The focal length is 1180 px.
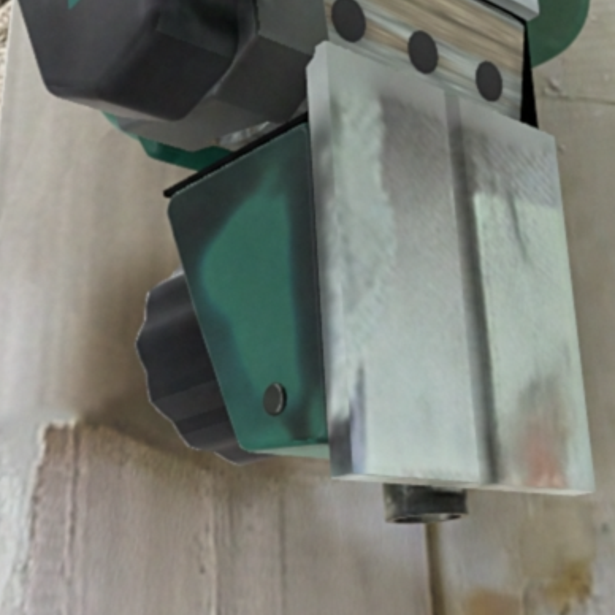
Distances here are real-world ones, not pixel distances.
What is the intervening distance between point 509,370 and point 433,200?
39 millimetres

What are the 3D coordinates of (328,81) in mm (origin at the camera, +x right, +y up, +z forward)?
(4, 44, 232)

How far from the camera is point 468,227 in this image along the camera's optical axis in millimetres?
251

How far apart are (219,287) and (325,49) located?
2.13 inches

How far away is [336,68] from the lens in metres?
0.235

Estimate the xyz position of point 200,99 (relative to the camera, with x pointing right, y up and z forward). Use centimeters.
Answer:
(-2.1, 4.1, 23.8)

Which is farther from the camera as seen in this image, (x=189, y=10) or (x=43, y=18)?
(x=43, y=18)

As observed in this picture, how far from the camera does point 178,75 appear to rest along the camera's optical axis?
230mm

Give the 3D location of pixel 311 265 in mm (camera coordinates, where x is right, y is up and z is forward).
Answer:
(1, 8, 229)

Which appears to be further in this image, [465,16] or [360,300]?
[465,16]

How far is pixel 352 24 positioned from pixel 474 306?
66 mm

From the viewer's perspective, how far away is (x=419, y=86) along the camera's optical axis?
0.251 metres

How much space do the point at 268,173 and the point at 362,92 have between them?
25 millimetres

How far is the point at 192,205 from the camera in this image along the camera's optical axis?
0.263 metres

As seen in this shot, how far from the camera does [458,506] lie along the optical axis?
24.1cm

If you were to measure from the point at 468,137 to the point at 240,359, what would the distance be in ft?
0.232

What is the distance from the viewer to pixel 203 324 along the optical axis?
25.3 centimetres

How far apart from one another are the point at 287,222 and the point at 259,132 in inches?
0.99

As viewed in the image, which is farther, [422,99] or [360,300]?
[422,99]

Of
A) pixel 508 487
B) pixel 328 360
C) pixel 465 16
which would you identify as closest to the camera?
pixel 328 360

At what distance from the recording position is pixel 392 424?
0.220 meters

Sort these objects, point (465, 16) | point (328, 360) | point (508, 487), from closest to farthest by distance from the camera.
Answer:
1. point (328, 360)
2. point (508, 487)
3. point (465, 16)

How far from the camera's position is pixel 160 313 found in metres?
0.286
